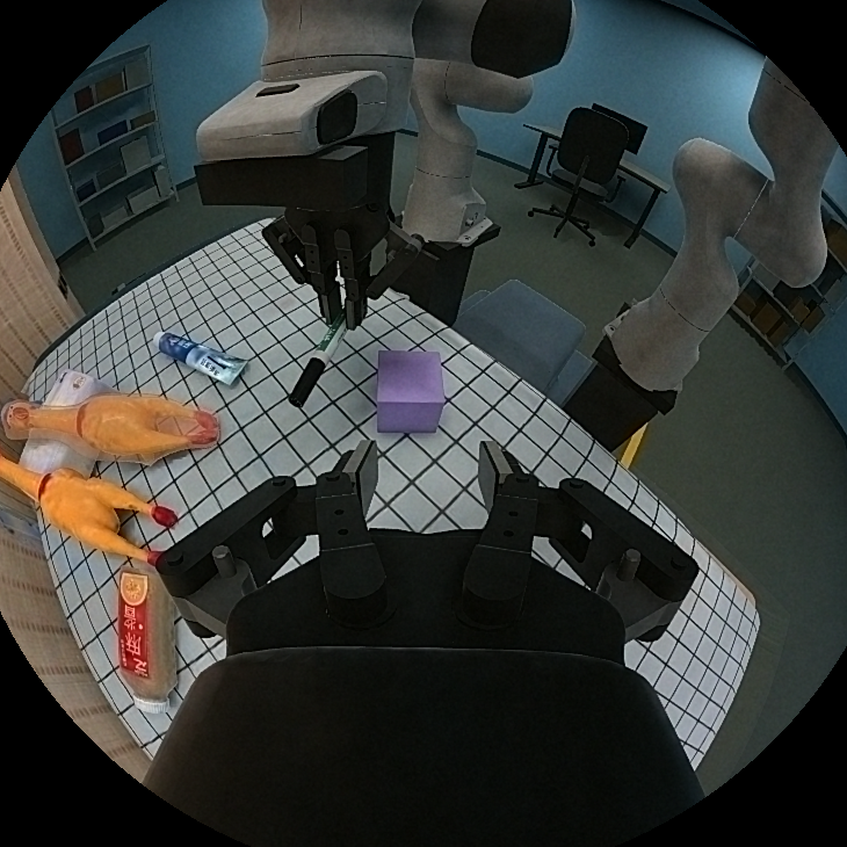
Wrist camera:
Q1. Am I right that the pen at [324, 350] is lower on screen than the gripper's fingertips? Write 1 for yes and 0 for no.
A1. 0

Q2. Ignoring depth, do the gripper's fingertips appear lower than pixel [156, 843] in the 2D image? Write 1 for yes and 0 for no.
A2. 0

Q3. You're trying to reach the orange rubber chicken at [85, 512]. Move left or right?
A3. Left

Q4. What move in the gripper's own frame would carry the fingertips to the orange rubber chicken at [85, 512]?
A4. Left 0.369 meters, down 0.098 meters, forward 0.026 meters

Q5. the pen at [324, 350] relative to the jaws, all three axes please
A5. Left 0.086 meters, up 0.041 meters, forward 0.124 meters

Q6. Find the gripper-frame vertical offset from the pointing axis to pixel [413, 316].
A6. Up 0.071 meters

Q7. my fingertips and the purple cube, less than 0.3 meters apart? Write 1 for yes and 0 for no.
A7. 1

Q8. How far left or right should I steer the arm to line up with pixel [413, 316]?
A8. Left 0.026 meters

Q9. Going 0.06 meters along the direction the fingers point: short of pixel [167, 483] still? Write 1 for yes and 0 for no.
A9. 1

